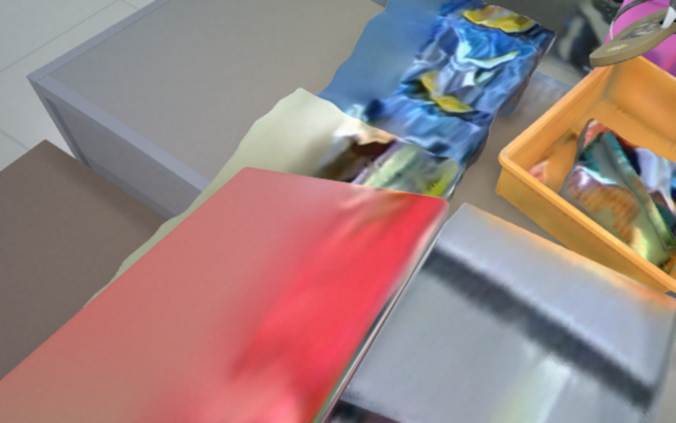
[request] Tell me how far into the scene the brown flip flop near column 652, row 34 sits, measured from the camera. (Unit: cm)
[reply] 67.0
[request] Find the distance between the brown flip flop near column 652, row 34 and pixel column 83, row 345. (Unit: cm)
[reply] 78.8
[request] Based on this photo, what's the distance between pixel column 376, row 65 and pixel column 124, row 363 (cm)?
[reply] 61.2
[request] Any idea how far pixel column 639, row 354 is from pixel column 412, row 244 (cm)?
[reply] 30.4
